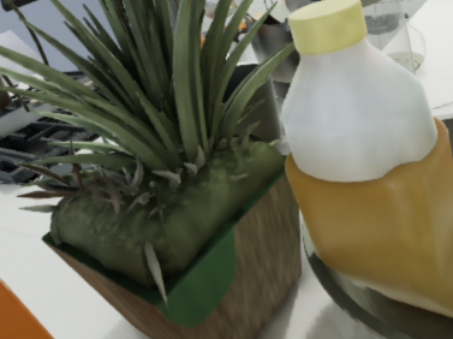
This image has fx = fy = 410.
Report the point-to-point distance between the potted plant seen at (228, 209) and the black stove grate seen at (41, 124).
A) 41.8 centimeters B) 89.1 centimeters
B
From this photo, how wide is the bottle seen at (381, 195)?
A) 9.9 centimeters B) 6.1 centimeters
A
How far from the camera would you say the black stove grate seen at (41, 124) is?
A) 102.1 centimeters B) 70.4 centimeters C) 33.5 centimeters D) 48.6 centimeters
A
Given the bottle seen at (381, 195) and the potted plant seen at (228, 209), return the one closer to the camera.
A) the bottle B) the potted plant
A
